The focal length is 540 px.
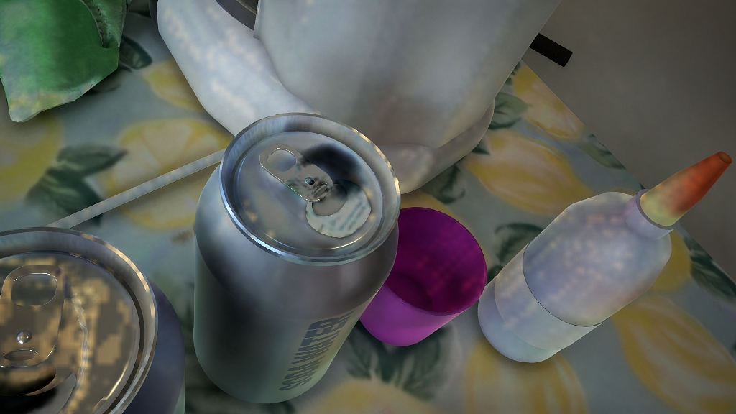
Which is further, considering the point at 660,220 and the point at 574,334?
the point at 574,334

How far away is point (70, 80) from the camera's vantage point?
28.8 centimetres

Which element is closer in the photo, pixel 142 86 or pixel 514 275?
pixel 514 275

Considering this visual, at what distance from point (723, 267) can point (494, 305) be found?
1511 millimetres

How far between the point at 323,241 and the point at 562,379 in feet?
0.634

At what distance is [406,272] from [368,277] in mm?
134

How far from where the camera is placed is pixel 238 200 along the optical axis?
0.150 meters

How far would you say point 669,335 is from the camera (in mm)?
319

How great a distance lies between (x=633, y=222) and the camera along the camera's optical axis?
0.670 ft

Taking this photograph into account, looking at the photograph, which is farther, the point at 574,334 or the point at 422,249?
the point at 422,249

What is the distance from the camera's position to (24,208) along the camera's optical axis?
0.258m

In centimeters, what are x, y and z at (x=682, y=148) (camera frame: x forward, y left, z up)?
(173.9, -101.3, 18.9)

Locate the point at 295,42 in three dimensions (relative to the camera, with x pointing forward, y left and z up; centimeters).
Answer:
(25.4, 3.4, 7.7)

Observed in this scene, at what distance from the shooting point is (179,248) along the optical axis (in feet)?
0.877

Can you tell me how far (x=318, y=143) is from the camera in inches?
6.64

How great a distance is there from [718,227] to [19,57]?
1.758m

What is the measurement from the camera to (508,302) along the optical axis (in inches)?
10.15

